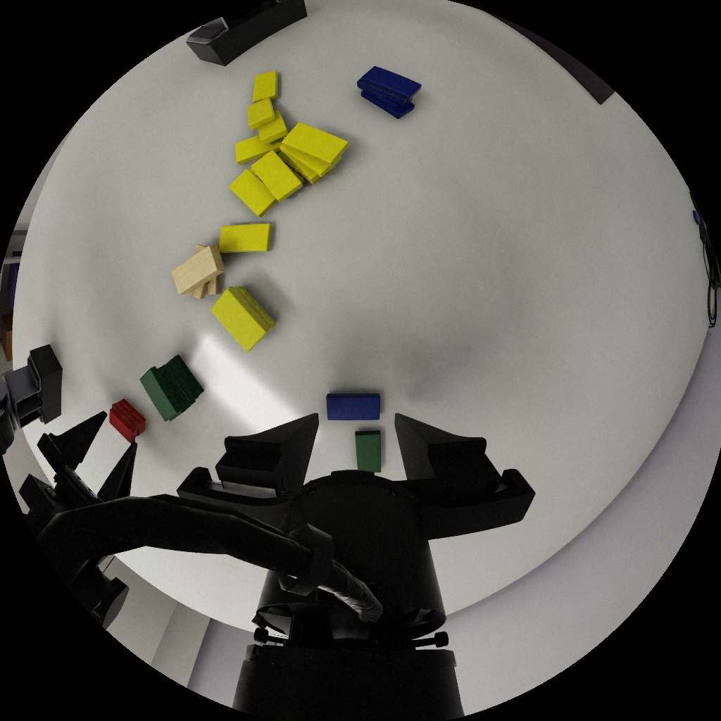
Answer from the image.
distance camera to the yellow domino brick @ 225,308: 156 millimeters
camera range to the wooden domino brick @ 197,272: 149 millimeters
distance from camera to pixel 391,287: 182 millimeters
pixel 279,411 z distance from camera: 208 millimeters
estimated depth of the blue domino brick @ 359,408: 198 millimeters
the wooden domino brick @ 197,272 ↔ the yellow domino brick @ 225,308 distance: 37 millimeters
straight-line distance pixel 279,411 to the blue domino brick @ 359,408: 70 millimeters
